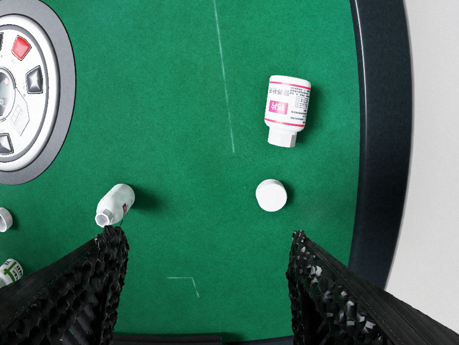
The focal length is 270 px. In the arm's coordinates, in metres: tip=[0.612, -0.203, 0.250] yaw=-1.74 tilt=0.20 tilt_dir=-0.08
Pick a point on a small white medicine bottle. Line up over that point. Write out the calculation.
Small white medicine bottle: at (287, 98)
Spot straight below the gripper: (216, 147)
Gap right in the picture ≈ 0.055 m
Gap up in the picture ≈ 0.052 m
Picture right, in the arm's axes = (cos(yaw), sin(yaw)) = (cos(-1.74), sin(-1.74)) = (-0.168, -0.986)
Picture up, in the arm's axes = (-sin(yaw), cos(yaw)) = (0.986, -0.168)
Move = gap right · picture right + gap up · picture up = 0.055 · (-0.168, -0.986) + 0.052 · (0.986, -0.168) = (0.042, -0.063) m
Target = tip + move = (0.612, -0.203) + (0.042, -0.063) = (0.654, -0.266) m
Length of the move = √(0.042² + (-0.063)²) = 0.076 m
Lined up before the move (within 0.02 m)? 0.076 ≥ 0.02, so no
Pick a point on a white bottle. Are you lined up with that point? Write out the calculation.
White bottle: at (111, 203)
Spot straight below the gripper: (216, 147)
Gap right in the picture ≈ -0.091 m
Gap up in the picture ≈ -0.043 m
Picture right, in the arm's axes = (cos(yaw), sin(yaw)) = (cos(-1.74), sin(-1.74)) = (-0.168, -0.986)
Picture up, in the arm's axes = (-sin(yaw), cos(yaw)) = (0.986, -0.168)
Move = gap right · picture right + gap up · picture up = -0.091 · (-0.168, -0.986) + (-0.043) · (0.986, -0.168) = (-0.027, 0.097) m
Target = tip + move = (0.612, -0.203) + (-0.027, 0.097) = (0.585, -0.106) m
Length of the move = √((-0.027)² + 0.097²) = 0.101 m
Lined up (within 0.02 m)? 0.101 ≥ 0.02, so no
